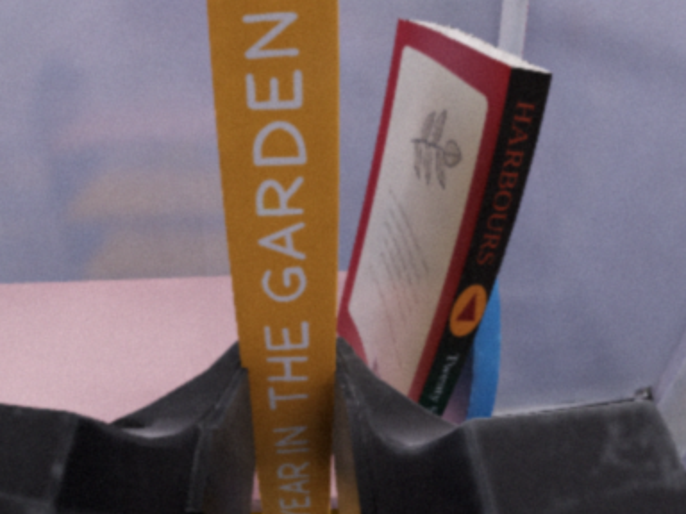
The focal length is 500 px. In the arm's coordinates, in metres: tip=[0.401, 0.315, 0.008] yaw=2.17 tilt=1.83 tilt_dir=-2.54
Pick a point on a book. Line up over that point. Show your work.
Book: at (477, 118)
Going straight down, the gripper lands at: (299, 494)
Gap right in the image ≈ 0.058 m
Gap up in the image ≈ 0.035 m
Image right, in the arm's axes = (cos(yaw), sin(yaw)) = (cos(2.17), sin(2.17)) = (-0.564, 0.826)
Image up, in the arm's axes = (-sin(yaw), cos(yaw)) = (-0.826, -0.564)
Move = gap right × image right + gap up × image up = 0.058 × (-0.564, 0.826) + 0.035 × (-0.826, -0.564) = (-0.062, 0.028) m
New position = tip + move = (0.401, 0.315) + (-0.062, 0.028) = (0.339, 0.343) m
Distance to move = √((-0.062)² + 0.028²) = 0.068 m
Lined up to begin with (within 0.02 m)? 0.068 ≥ 0.02, so no
